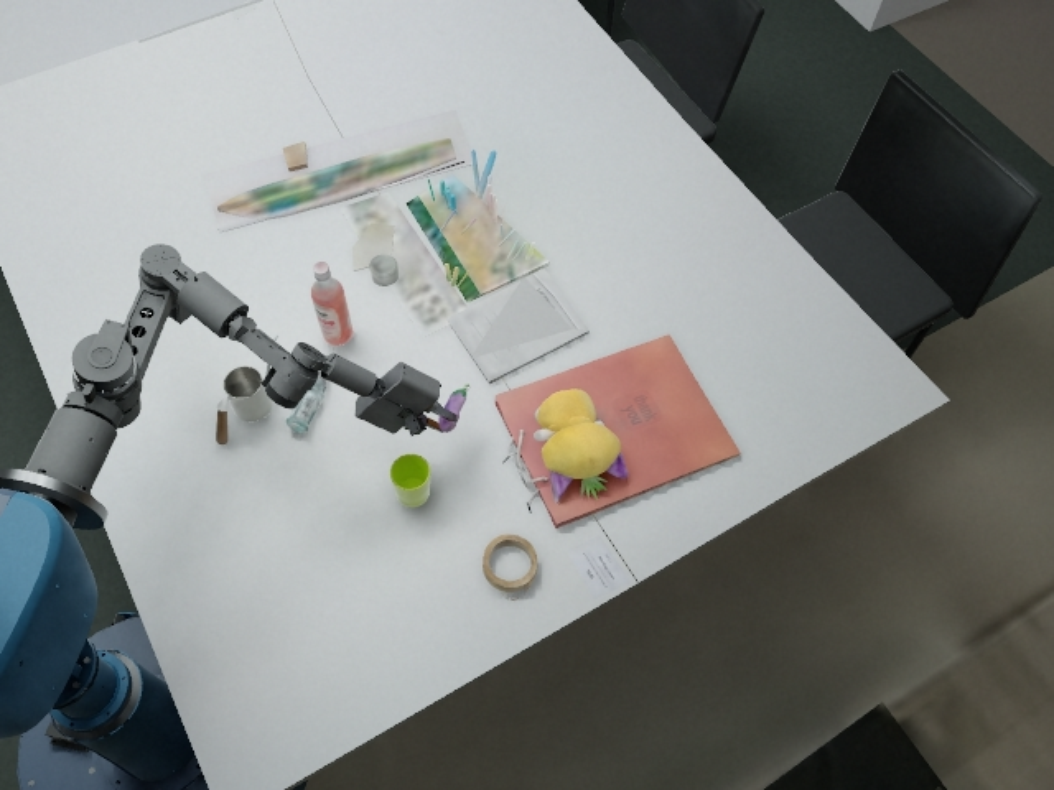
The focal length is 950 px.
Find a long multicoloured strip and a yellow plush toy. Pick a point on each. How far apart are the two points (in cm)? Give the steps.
Long multicoloured strip: at (237, 186), depth ≈ 216.2 cm
Yellow plush toy: at (572, 446), depth ≈ 175.3 cm
Difference in the image plane ≈ 93.3 cm
Depth difference = 216.2 - 175.3 = 40.9 cm
Distance = sqrt(difference in the image plane^2 + depth difference^2) = sqrt(93.3^2 + 40.9^2) = 101.9 cm
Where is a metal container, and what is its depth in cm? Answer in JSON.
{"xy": [247, 402], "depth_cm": 179.7}
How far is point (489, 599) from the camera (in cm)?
169.2
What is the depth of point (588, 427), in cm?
176.0
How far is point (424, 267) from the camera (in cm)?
206.0
